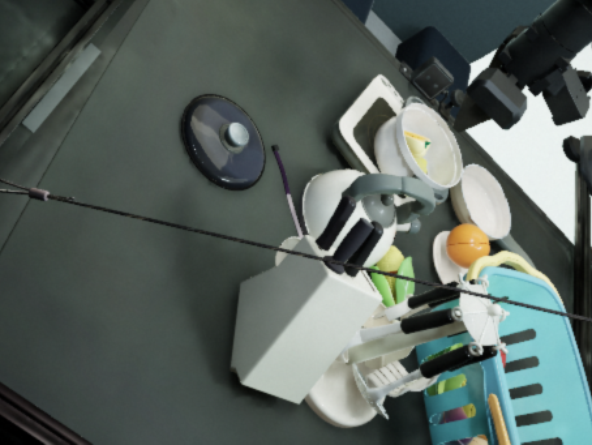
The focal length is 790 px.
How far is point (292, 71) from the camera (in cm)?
101.9
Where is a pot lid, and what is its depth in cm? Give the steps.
Location: (210, 129)
Edge pixels: (194, 98), (252, 186)
Size in the image = √((252 − 194)² + (186 − 98)²) = 105 px
Actual size ≈ 11.6 cm
Distance = focal length × actual size / size in the image = 790 × 11.6 / 105 = 87.3 cm
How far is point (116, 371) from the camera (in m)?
0.674
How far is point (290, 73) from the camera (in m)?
1.013
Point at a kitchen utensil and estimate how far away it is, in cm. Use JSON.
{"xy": [434, 317], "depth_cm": 72.4}
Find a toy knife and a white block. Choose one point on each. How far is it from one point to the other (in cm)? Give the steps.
Toy knife: at (337, 226), depth ≈ 73.4 cm
White block: at (281, 302), depth ≈ 73.4 cm
Offset in the image plane ≈ 8.7 cm
Depth offset = 73.4 − 73.4 = 0.0 cm
Distance = √(offset in the image plane² + depth offset²) = √(8.7² + 0.0²) = 8.7 cm
